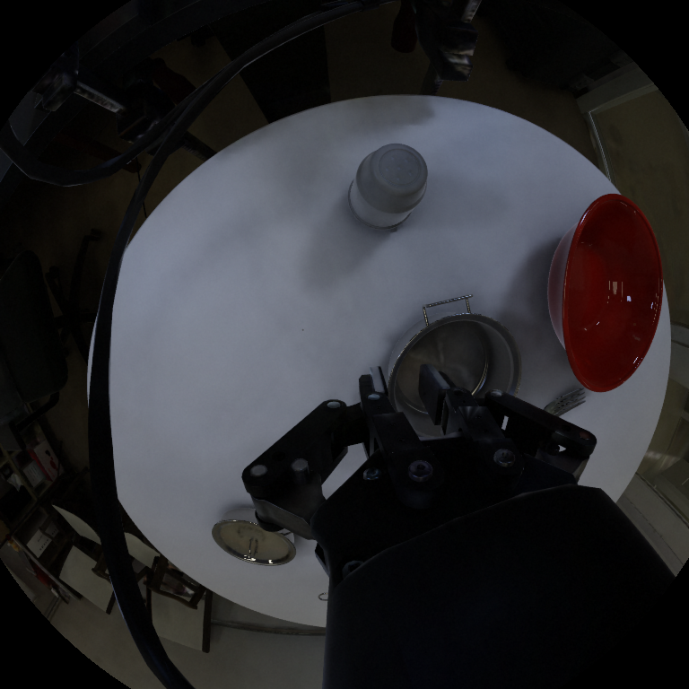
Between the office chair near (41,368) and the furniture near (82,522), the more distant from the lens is the furniture.
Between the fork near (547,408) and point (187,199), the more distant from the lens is the fork near (547,408).
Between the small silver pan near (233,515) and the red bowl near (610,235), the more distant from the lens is the small silver pan.
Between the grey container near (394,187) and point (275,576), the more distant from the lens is point (275,576).
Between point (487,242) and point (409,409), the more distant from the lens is point (409,409).
